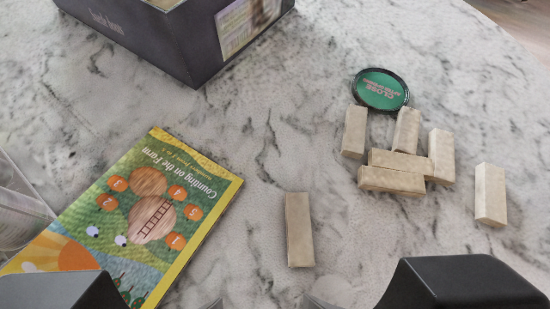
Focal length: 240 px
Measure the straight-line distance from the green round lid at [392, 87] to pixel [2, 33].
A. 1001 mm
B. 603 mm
B
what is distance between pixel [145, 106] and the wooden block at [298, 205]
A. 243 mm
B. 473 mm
A
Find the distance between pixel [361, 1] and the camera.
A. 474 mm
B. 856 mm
A
